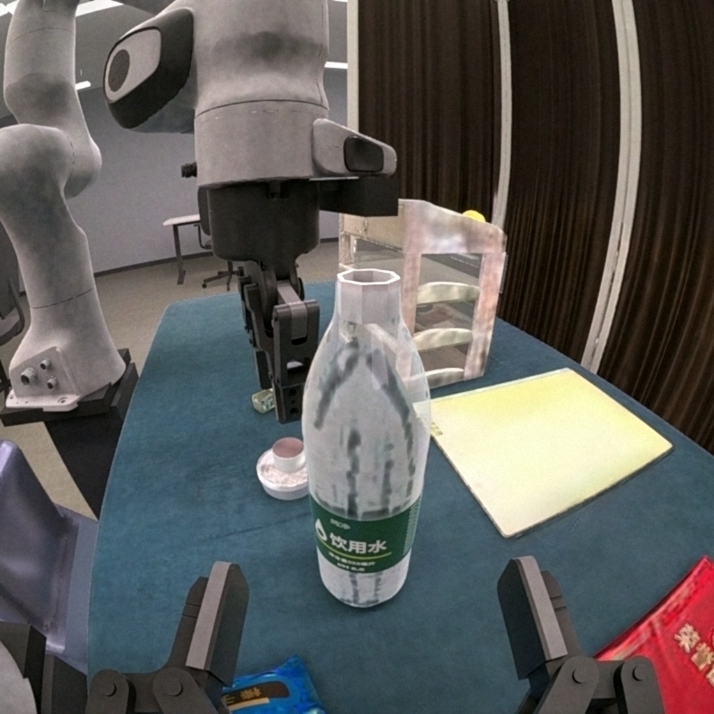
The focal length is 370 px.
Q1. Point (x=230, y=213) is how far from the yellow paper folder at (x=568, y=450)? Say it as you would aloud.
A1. Three hundred ninety-seven millimetres

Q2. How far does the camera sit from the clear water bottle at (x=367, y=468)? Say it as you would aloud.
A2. One hundred forty-seven millimetres

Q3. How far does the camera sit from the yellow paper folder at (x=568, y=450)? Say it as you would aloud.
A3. Three hundred fifty-six millimetres

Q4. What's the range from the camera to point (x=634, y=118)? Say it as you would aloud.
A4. Five hundred one millimetres

